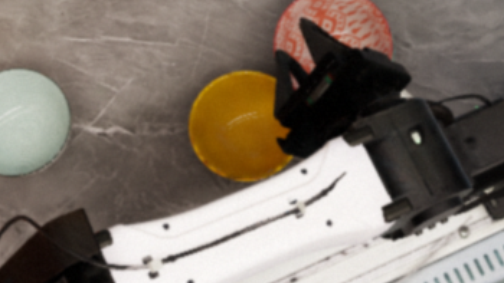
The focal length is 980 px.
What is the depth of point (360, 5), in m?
0.973
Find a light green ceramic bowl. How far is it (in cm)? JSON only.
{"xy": [13, 117], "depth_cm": 102.6}
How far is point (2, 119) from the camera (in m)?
1.023
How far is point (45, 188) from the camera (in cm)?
102.0
